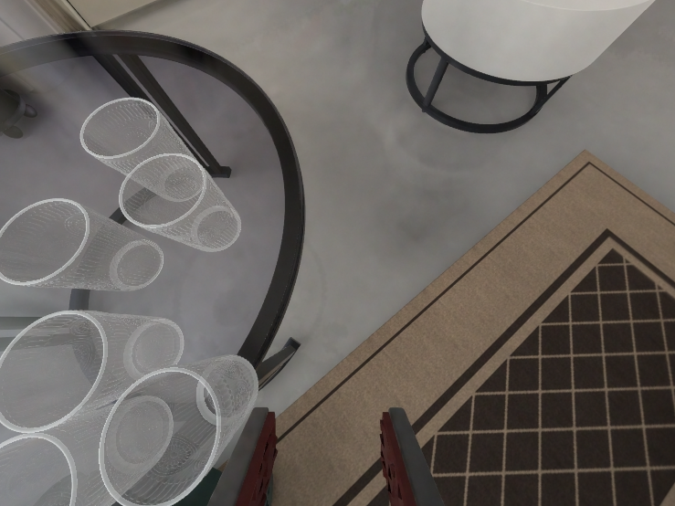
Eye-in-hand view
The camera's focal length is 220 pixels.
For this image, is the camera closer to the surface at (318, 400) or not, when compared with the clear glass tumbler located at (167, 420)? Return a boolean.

False

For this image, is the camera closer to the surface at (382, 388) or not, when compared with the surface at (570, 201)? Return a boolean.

True

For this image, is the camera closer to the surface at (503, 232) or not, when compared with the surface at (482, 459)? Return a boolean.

False

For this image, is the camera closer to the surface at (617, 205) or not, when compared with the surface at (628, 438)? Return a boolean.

False

